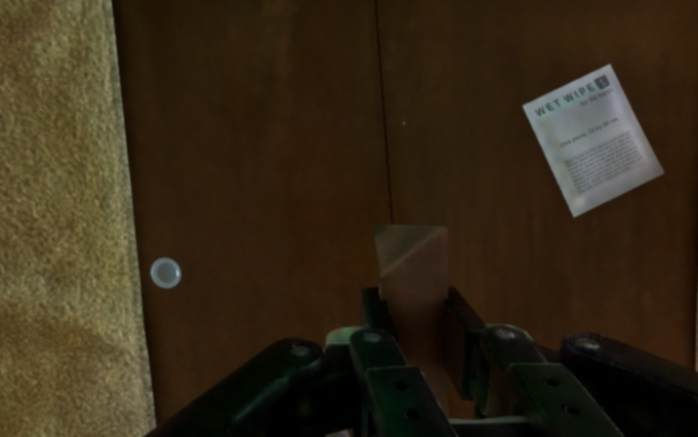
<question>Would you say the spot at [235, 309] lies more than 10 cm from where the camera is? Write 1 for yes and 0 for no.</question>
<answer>1</answer>
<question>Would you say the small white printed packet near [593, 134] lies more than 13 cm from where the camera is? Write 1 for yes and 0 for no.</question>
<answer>1</answer>
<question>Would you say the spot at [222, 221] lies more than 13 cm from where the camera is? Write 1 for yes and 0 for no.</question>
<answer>1</answer>
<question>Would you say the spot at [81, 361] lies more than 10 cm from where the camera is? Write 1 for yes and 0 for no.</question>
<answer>1</answer>
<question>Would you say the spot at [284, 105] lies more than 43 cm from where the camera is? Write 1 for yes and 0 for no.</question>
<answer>0</answer>
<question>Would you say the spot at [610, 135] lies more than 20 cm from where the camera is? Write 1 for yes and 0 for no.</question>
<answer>1</answer>
